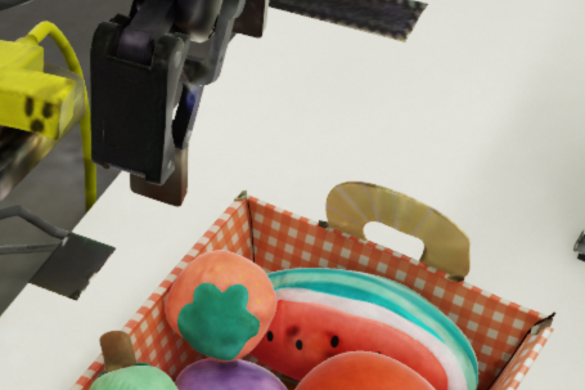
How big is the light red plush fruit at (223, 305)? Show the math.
Real size ≈ 5.2 cm
Endpoints: (178, 275), (265, 333)
Size in the image = √((265 − 178)² + (333 − 275)²) = 105 px
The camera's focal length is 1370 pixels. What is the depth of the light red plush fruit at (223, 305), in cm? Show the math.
Depth = focal length × real size / size in the image = 1370 × 5.2 / 105 = 67.8 cm
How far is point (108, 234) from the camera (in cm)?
87.4
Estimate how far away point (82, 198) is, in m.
2.01
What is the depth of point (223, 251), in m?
0.69
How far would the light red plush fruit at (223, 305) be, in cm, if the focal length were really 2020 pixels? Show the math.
Depth = focal length × real size / size in the image = 2020 × 5.2 / 105 = 100.0 cm
